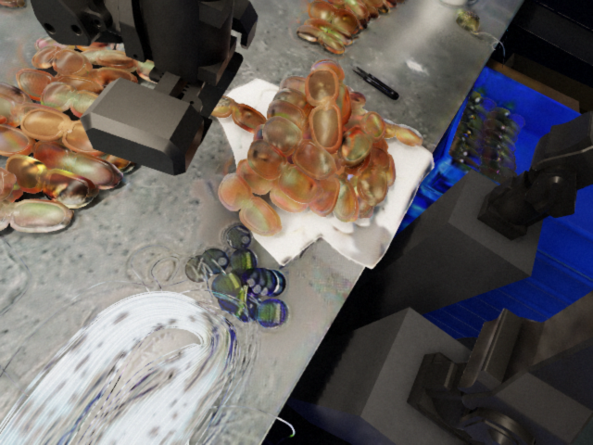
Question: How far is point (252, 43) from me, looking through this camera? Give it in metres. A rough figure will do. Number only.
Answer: 0.57

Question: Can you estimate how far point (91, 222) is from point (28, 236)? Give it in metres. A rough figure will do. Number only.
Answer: 0.06

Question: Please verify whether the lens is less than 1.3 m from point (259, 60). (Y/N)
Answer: Y

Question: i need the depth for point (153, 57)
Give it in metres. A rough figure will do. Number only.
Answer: 0.20

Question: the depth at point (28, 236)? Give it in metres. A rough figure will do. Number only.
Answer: 0.33

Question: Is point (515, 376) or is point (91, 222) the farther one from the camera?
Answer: point (91, 222)

